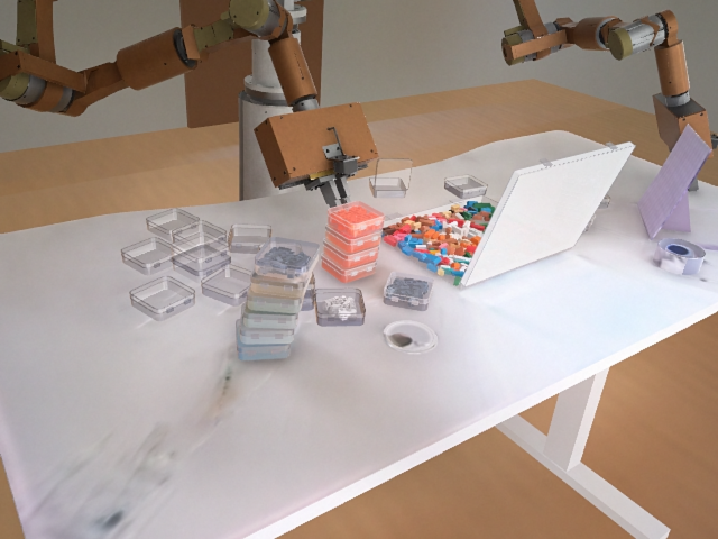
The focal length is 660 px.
Q: What's the distance to the light blue box at pixel 259,355 from the camera position (centimetres)? Roughly is fine. Return JSON.
A: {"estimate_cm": 68}
Q: What's the distance to the empty clear small box at pixel 473,186 from the camera position (centimetres)? Roughly is fine. Return JSON.
A: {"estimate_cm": 109}
Q: What's the distance to pixel 315,152 from the camera position (centimetres)? Roughly is fine. Return JSON.
A: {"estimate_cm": 87}
Q: What's the distance to the purple baseplate at pixel 666,183 from the camera position (centimetres)? Roughly is fine. Return JSON.
A: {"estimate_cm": 103}
Q: What's the distance to pixel 288,25 from the camera position (centimetres)? Roughly is fine. Return JSON.
A: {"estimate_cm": 89}
